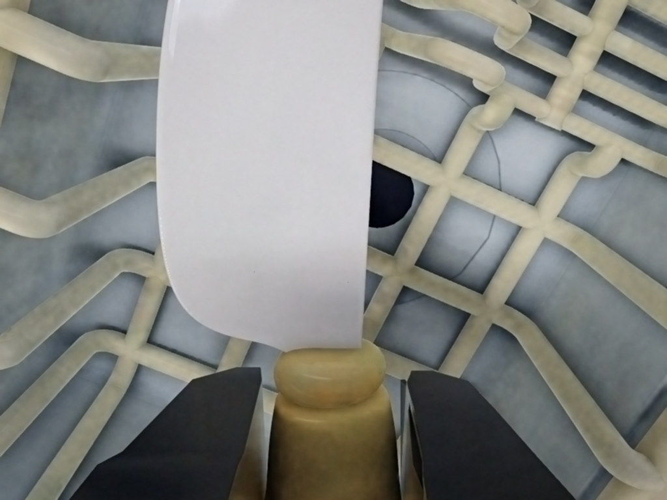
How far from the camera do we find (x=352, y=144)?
0.069m

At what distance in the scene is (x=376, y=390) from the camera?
0.083 m

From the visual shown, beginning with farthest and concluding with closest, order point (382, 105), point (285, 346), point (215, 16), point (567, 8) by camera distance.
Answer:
point (382, 105) → point (567, 8) → point (285, 346) → point (215, 16)

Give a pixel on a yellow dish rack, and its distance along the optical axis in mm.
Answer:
(641, 484), 97 mm

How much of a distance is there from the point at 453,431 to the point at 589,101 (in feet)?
0.298

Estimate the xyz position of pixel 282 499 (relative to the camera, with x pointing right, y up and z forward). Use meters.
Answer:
(-0.008, -0.038, 0.087)

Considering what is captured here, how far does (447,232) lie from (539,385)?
0.042 metres

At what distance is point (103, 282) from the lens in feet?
0.418

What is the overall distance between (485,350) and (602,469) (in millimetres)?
48

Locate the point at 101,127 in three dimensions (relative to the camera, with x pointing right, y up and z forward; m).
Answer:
(-0.053, 0.028, 0.130)

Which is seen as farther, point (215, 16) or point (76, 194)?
point (76, 194)

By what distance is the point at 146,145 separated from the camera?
138mm

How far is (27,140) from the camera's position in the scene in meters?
0.104

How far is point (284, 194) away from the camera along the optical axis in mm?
71

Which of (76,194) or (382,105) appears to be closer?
(76,194)

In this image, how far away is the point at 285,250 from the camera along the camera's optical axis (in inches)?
2.93

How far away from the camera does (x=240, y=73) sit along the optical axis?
63 mm

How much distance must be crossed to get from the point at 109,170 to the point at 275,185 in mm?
85
